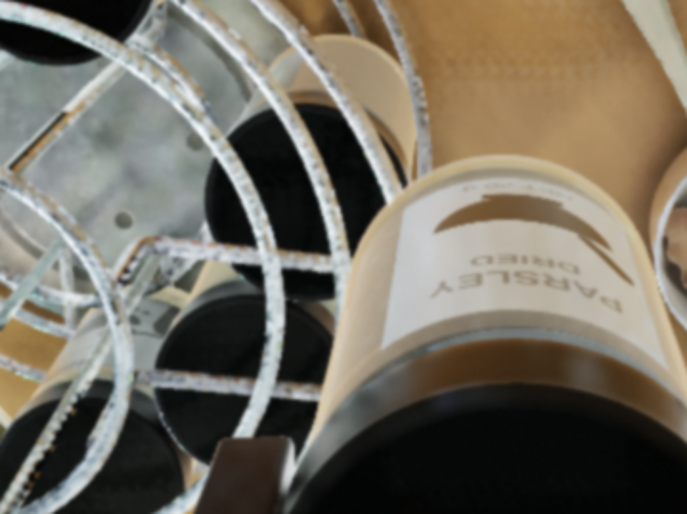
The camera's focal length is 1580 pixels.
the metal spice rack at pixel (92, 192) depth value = 0.444 metres.
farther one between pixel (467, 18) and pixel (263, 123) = Pixel (467, 18).
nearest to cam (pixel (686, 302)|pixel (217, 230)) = Pixel (217, 230).
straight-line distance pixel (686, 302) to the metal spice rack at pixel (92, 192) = 0.170 metres.
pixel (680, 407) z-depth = 0.141 metres.
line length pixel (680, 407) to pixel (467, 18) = 0.303 metres.
